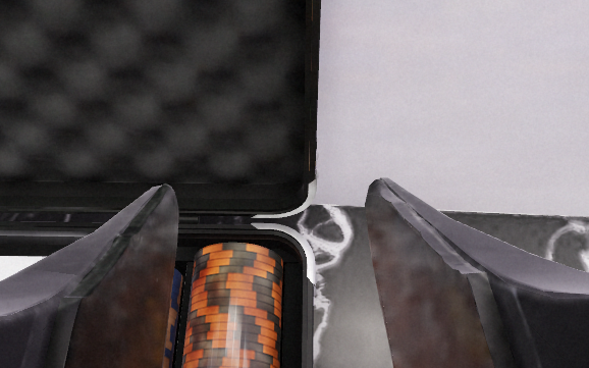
Q1. How far off is pixel (x=60, y=223) from whoever took this picture, in centimeters?
A1. I'd estimate 25.7 centimeters.

Q2. Say the depth of pixel (x=120, y=358). (in centimeters)
A2. Roughly 9.7 centimeters.

Q3. Depth estimate for pixel (x=218, y=86), please. (in centimeters)
A3. I'd say 21.9 centimeters.

